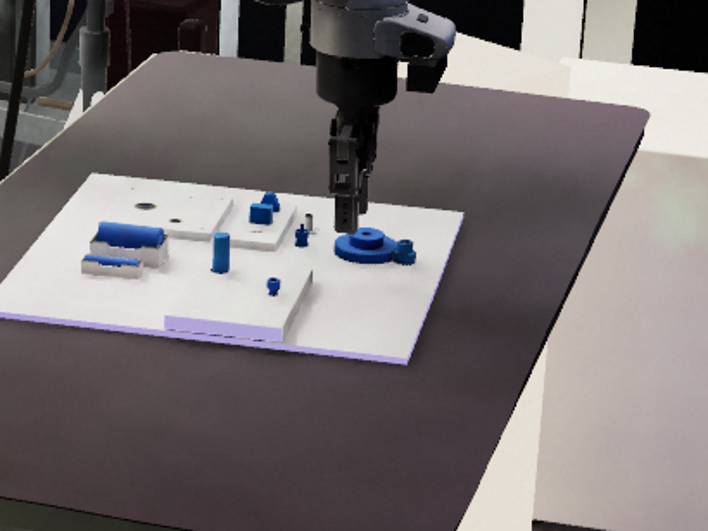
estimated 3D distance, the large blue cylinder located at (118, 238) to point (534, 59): 104 centimetres.
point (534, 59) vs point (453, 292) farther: Point (534, 59).
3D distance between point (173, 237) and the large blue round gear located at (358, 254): 18 centimetres.
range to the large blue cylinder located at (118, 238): 242 centimetres.
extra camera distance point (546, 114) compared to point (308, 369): 71 centimetres.
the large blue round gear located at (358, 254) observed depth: 246 centimetres.
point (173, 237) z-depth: 250 centimetres.
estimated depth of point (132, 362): 223 centimetres.
